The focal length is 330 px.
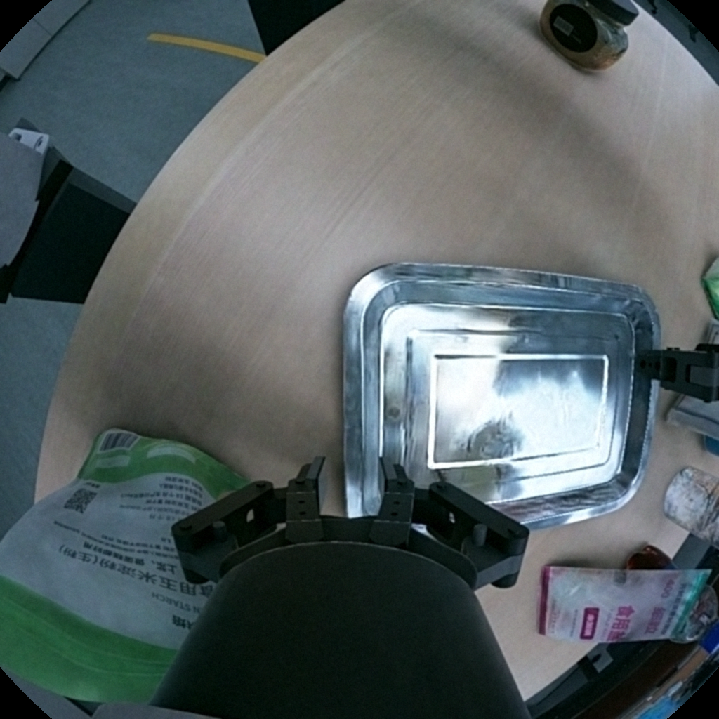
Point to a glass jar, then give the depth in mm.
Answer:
(567,54), 177 mm

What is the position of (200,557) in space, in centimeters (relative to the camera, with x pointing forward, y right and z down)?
(9.1, -5.6, 7.0)

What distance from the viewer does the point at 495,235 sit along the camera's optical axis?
0.657 feet

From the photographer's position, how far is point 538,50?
18.6 centimetres

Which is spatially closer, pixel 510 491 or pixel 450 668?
pixel 450 668

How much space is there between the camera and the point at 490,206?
199mm

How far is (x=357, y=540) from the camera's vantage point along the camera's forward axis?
102mm

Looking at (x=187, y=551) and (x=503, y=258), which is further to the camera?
(x=503, y=258)

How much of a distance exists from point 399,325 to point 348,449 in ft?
0.271

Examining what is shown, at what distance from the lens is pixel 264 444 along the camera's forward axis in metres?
0.209

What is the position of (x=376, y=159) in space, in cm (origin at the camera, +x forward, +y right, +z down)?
(19.7, 1.2, -13.9)

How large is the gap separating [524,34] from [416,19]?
0.387ft

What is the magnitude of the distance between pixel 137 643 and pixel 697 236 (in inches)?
20.83

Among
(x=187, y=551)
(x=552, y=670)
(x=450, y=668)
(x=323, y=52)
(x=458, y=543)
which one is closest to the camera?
(x=450, y=668)

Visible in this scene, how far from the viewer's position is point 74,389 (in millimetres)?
208

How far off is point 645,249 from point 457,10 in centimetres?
30.3

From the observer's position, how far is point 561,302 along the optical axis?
19.5 centimetres

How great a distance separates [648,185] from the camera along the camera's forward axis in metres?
0.195
